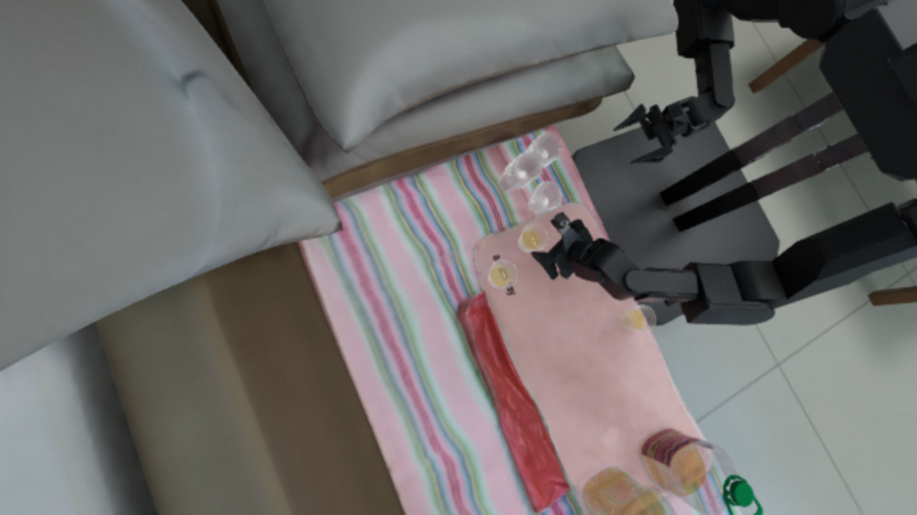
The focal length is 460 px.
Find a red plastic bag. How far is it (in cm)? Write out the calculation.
Position in the image: (480, 318)
Edges: (468, 298), (553, 504)
Apparent size = sqrt((553 - 468)^2 + (504 - 298)^2) = 223 px
Physical size ≈ 48.2 cm
Distance from the camera = focal length * physical size / apparent size = 460 * 48.2 / 223 = 99.4 cm
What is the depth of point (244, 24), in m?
0.807
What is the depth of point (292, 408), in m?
0.729
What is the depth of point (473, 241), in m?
1.109
